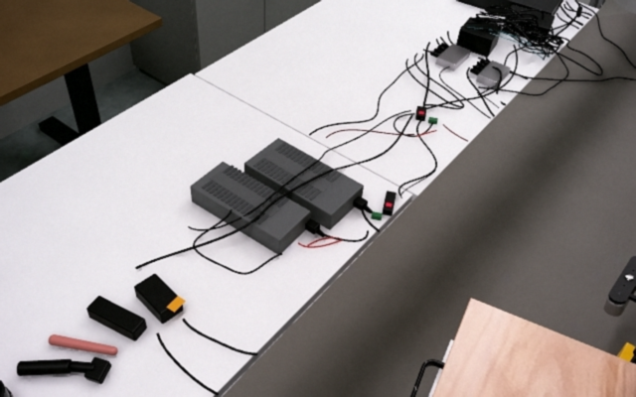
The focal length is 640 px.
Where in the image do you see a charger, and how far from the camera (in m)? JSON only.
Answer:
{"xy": [230, 193], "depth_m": 1.322}

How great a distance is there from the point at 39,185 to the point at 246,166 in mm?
448

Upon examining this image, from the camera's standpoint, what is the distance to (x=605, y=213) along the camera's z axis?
1.408 meters

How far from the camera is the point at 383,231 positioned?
1331 millimetres

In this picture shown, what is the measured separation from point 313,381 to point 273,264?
0.267 metres

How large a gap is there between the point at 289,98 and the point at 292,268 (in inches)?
22.00

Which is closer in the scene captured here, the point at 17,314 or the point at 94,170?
the point at 17,314

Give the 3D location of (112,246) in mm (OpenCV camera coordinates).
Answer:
(-407, 96, 1267)

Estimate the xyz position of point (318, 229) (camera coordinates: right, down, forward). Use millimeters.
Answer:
(1, 64, 1298)

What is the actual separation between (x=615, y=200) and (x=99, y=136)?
1.194 m

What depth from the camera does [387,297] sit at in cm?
121.2

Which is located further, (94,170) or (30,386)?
(94,170)

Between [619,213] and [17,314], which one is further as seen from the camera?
[619,213]

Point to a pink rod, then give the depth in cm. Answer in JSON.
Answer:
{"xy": [96, 348], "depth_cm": 108.8}

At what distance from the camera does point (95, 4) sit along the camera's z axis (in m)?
1.945

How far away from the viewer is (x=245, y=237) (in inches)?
51.35

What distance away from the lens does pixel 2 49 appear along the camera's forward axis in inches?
68.75

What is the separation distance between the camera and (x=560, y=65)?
183.1cm

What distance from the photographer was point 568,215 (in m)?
1.397
